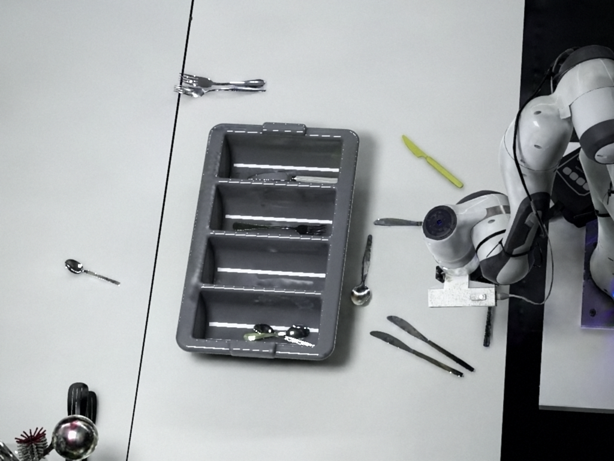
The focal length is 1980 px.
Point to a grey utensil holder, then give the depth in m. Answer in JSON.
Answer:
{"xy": [277, 287], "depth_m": 4.141}

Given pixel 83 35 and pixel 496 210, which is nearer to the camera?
pixel 496 210

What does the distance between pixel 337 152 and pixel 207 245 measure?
35.7cm

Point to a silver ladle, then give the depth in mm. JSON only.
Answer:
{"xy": [72, 436], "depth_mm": 3751}

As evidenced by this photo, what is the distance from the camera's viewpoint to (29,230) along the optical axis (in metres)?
4.28

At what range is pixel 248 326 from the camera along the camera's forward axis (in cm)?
410.5

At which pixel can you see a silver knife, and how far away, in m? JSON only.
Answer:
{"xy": [411, 328], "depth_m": 4.067}

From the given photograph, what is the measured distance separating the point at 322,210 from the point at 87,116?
599 mm

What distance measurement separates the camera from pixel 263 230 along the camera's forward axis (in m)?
4.21

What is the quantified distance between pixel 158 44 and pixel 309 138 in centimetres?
48.8

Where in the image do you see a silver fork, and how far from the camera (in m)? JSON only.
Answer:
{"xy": [301, 230], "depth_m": 4.192}

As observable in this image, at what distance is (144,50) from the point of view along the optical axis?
446.3 cm

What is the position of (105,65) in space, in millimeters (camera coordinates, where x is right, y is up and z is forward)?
(-453, 372, 4457)

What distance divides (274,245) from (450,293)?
1.498 feet

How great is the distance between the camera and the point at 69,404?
399.6cm

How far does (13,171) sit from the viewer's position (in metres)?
4.36

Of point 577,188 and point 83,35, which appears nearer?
point 577,188

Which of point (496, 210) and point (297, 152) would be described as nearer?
point (496, 210)

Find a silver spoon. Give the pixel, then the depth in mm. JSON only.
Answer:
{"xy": [294, 333], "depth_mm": 4073}

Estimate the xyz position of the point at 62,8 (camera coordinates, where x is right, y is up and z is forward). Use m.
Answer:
(-0.562, 0.510, 4.543)

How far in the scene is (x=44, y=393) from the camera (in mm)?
4098

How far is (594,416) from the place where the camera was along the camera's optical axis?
4.61 meters
